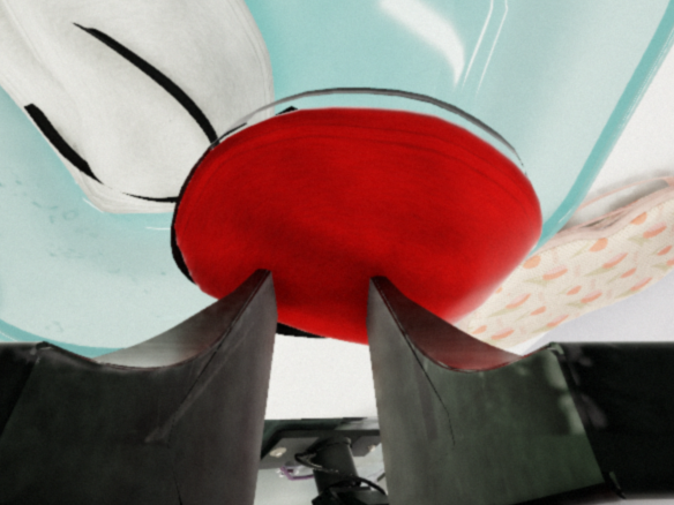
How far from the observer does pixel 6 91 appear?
0.19 meters

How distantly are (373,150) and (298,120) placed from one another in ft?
0.06

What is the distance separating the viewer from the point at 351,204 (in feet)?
0.36

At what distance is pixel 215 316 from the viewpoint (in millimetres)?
90

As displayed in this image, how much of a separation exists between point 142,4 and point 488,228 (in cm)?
16.9

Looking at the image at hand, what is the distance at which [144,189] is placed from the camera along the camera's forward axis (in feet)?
0.76

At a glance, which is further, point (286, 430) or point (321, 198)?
point (286, 430)

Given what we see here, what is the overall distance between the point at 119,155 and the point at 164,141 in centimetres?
2.6

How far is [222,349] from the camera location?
0.08 meters

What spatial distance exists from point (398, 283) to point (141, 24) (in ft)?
0.51

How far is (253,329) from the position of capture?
0.10 metres

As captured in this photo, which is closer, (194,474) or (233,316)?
(194,474)

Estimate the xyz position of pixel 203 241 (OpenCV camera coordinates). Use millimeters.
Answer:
(-40, -3, 123)

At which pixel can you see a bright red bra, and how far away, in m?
(302, 203), 0.111 m

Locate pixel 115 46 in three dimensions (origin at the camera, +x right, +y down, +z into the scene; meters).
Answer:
(-0.093, -0.087, 0.173)

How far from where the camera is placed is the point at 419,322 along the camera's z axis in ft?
0.29

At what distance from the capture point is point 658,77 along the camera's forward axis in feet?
1.15

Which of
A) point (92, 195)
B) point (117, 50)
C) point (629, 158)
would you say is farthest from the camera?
point (629, 158)
